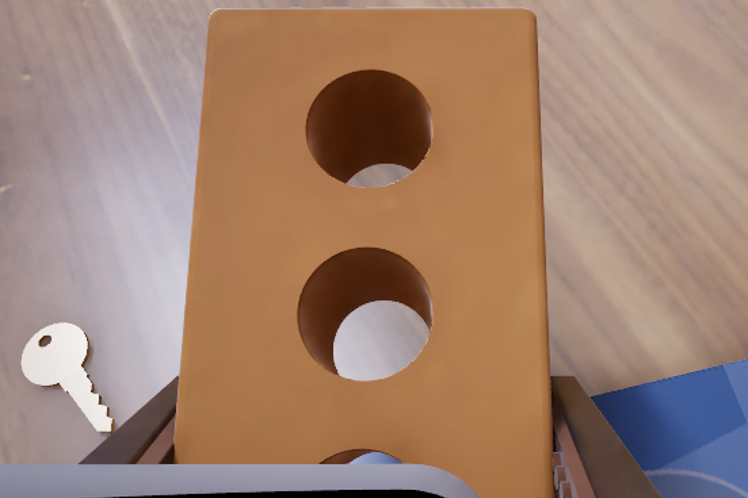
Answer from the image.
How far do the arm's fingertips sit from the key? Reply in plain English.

The key is 16.1 centimetres away.

